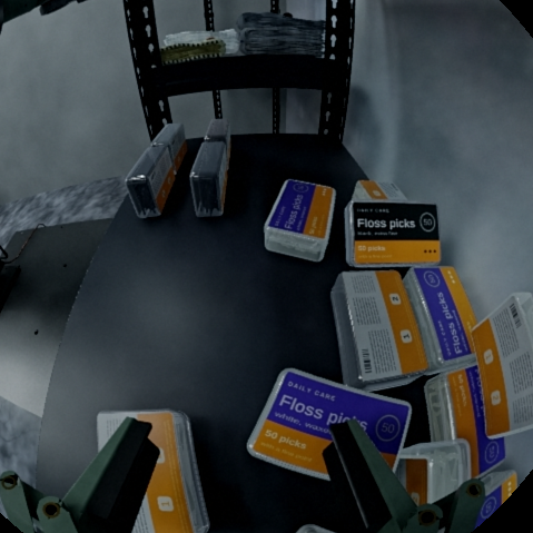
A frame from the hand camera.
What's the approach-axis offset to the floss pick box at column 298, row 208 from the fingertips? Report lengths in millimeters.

143 millimeters

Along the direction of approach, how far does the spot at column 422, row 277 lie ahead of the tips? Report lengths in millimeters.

77 millimeters

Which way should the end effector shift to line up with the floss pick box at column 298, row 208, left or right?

right

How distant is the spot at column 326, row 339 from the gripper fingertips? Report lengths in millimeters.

99 millimeters

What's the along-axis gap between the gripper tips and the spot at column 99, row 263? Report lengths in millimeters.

144 millimeters

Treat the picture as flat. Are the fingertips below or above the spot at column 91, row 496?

above

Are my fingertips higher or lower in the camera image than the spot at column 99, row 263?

lower

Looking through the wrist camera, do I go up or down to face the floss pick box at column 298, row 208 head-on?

up

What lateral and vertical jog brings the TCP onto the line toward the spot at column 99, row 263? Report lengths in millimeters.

155 millimeters to the left / 54 millimeters up

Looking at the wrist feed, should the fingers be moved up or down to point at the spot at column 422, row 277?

up

